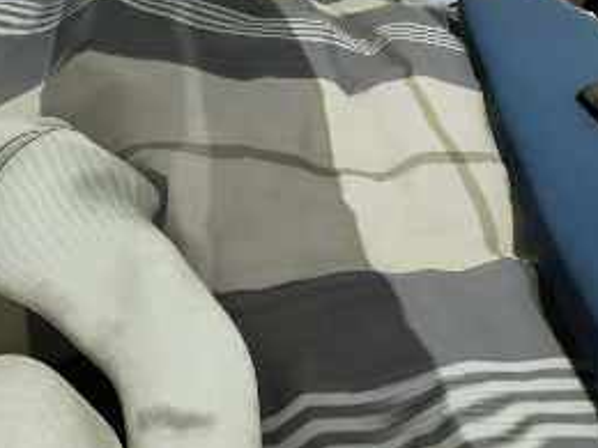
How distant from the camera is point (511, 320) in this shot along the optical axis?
264mm

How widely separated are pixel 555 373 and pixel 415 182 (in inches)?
5.05

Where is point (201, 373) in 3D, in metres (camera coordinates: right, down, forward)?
(-0.030, 0.048, 0.213)

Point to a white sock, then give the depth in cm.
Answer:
(31,228), 23.1 cm

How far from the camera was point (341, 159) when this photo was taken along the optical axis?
341mm

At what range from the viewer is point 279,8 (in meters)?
0.46

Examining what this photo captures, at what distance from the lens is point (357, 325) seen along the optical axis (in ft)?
0.81

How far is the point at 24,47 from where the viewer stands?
372 millimetres

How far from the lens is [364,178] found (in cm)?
33.1

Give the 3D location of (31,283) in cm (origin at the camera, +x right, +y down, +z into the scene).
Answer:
(-8.7, 1.8, 22.3)

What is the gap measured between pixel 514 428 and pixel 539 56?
0.32 meters

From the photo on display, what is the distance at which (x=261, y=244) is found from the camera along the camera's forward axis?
0.908ft

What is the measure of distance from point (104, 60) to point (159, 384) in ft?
0.63

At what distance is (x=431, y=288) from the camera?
270mm
